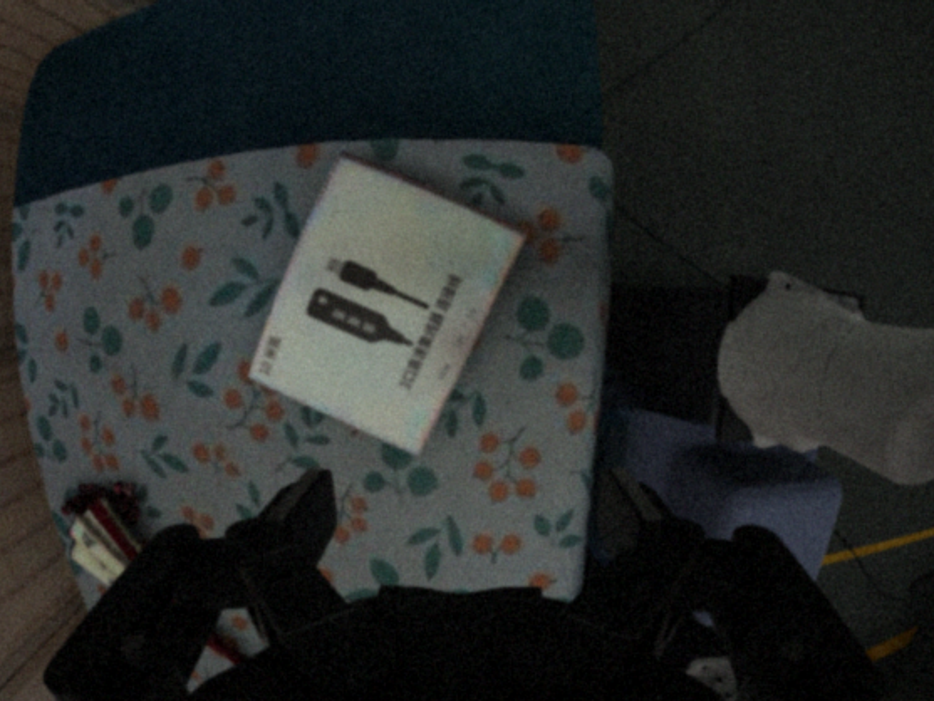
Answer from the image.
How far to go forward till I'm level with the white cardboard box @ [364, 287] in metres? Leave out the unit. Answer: 0.226
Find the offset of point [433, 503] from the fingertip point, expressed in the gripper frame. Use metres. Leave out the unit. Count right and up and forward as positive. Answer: (-0.037, -0.146, 0.273)
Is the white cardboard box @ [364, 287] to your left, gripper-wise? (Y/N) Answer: Y.
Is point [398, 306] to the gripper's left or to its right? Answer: left
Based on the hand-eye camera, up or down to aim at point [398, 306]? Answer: up
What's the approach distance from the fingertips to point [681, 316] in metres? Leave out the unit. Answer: 0.374
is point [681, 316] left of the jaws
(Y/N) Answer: N.
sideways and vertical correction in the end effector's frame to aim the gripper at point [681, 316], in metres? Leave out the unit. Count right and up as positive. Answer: (0.245, 0.038)
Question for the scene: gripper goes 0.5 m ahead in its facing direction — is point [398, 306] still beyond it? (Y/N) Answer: N.
